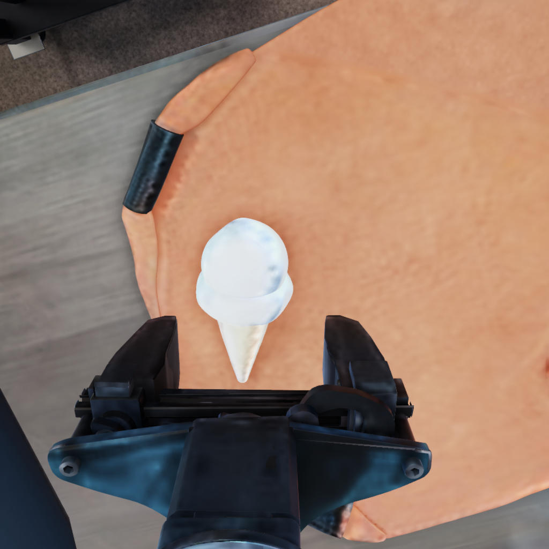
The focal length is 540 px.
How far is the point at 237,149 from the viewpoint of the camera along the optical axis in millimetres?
239

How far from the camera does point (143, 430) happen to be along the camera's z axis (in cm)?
14.3

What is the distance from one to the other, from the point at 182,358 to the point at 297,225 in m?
0.09

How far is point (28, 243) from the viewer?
26.0cm

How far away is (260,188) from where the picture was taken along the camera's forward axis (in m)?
0.25

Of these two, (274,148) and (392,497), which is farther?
(392,497)

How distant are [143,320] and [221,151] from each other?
97mm

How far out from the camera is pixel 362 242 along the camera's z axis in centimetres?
25.6

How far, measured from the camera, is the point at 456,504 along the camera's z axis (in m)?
0.32

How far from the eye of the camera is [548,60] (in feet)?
0.74

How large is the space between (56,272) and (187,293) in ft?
0.21

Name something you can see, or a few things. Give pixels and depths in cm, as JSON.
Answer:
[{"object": "white ice cream cone", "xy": [247, 272], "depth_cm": 21.8}]

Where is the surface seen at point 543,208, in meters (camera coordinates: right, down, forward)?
(0.125, -0.031, 0.250)

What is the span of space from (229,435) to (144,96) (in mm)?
159

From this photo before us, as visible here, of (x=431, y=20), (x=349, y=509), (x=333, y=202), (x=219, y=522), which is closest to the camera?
(x=219, y=522)

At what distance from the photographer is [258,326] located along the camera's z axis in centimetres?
24.3

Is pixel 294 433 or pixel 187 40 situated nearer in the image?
pixel 294 433

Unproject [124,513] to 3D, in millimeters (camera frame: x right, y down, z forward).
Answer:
(-91, 145, 328)
